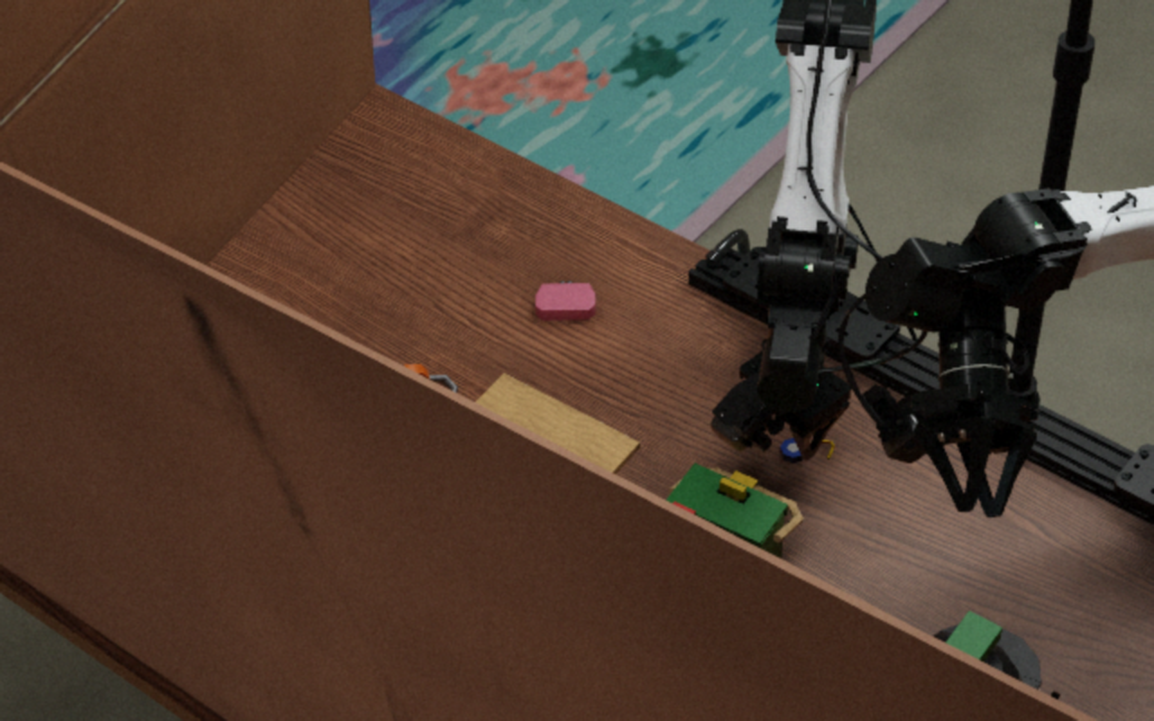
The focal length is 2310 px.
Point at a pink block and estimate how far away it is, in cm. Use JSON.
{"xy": [554, 303], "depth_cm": 259.1}
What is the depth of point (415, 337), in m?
2.587
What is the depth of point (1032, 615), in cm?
229.4
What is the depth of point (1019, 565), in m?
2.338
